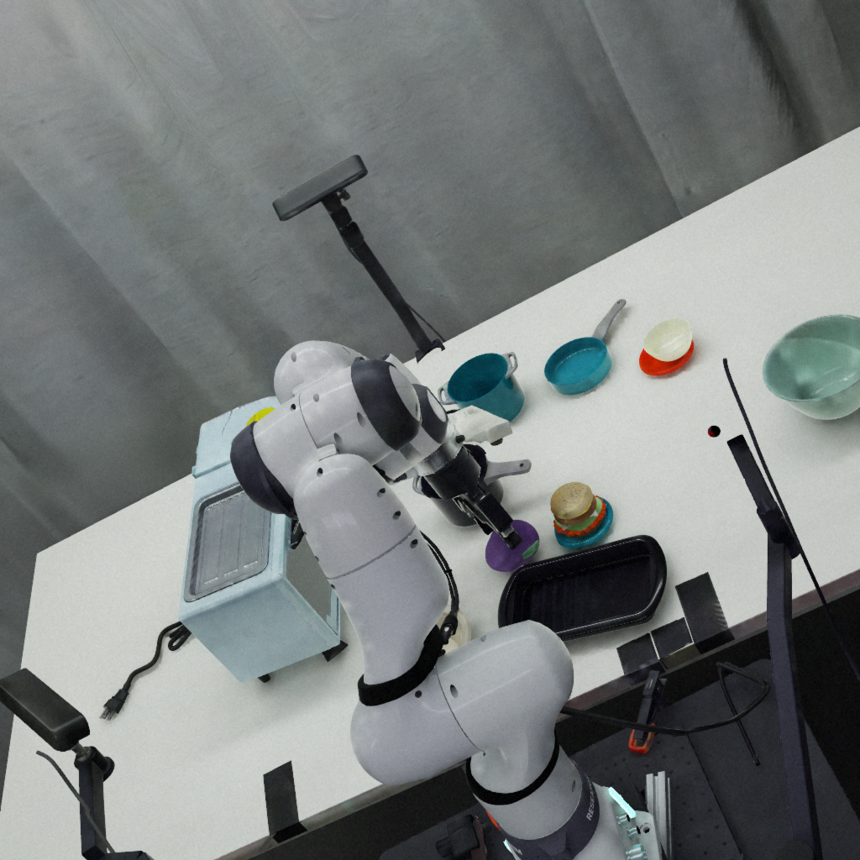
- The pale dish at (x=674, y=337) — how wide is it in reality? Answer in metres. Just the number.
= 0.08
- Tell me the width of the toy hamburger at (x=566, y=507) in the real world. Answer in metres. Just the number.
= 0.08
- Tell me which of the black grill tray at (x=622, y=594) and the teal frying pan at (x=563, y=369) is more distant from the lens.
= teal frying pan
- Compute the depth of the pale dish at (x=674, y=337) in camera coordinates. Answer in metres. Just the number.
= 2.31
